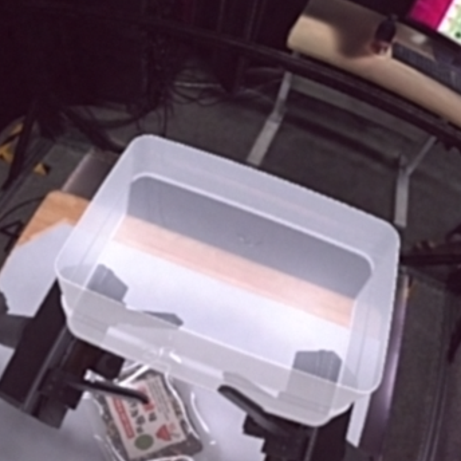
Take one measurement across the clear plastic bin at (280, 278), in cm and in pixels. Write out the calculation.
Actual span ≈ 16.1 cm
Edge pixels: (193, 385), (271, 176)
Span in pixels = √((271 − 193)² + (385 − 176)²) = 223 px
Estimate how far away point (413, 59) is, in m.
1.095
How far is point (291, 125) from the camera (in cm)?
191.4
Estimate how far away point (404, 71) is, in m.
1.073
